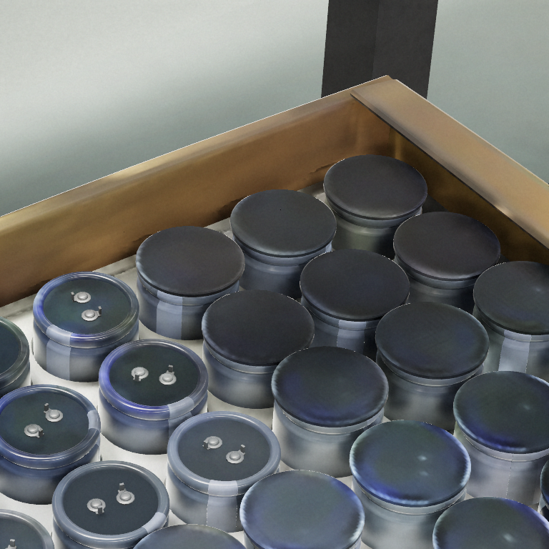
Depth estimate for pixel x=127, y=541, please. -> 68.5 cm
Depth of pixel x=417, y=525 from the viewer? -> 70.4 cm
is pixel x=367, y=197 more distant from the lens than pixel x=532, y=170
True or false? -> False
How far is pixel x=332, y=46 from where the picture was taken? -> 118.8 cm
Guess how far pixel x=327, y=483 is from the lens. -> 70.3 cm
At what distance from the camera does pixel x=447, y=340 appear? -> 75.8 cm
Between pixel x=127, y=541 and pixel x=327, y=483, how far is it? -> 6.8 cm
